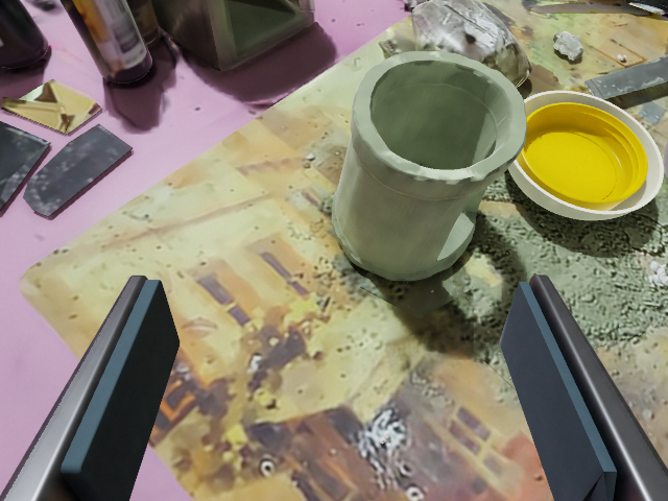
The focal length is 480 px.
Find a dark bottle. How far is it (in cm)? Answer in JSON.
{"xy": [103, 20], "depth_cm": 24.5}
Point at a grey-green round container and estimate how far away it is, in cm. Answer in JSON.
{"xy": [403, 216], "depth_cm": 18.9}
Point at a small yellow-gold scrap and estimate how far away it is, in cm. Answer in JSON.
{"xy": [71, 108], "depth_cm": 27.0}
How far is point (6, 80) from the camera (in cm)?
27.8
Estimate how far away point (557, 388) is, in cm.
8.6
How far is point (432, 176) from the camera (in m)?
0.166
